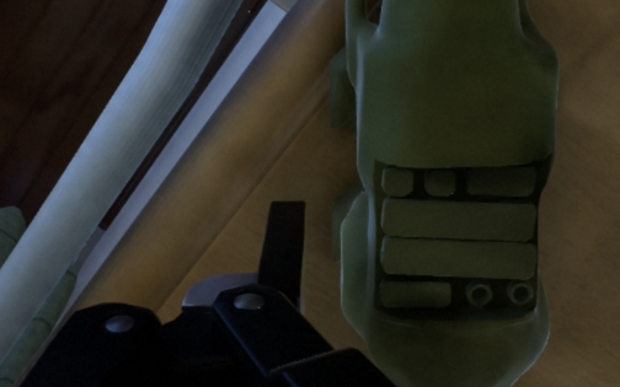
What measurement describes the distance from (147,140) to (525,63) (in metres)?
0.185

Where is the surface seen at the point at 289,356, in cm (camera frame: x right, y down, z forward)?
(-0.3, 2.1, 10.5)

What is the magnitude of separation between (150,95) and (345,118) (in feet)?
0.382

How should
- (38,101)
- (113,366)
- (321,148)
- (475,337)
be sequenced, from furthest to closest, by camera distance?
(38,101), (321,148), (475,337), (113,366)

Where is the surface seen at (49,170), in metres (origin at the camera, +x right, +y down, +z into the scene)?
(-0.387, -0.035, 1.188)

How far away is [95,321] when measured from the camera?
0.113 m

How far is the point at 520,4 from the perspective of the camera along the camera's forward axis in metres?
0.174

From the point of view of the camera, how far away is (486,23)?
0.474ft

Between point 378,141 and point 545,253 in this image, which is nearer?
point 378,141

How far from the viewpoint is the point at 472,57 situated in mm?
145

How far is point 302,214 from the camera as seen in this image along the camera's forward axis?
6.00 inches

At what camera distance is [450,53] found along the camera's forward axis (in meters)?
0.145

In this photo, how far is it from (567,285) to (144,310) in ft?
0.456

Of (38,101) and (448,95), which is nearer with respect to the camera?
(448,95)

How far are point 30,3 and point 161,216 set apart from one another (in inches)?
38.41

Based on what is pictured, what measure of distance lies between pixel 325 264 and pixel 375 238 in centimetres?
6.1

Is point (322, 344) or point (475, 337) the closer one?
point (322, 344)

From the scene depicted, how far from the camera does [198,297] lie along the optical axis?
12.9 centimetres

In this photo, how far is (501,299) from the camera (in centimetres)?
16.1

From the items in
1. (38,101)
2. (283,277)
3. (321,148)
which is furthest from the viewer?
(38,101)

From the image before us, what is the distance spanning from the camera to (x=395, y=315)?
0.527ft

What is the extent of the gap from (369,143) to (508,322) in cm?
4.5

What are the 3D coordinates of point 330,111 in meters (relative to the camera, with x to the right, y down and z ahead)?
(0.005, -0.020, 0.199)
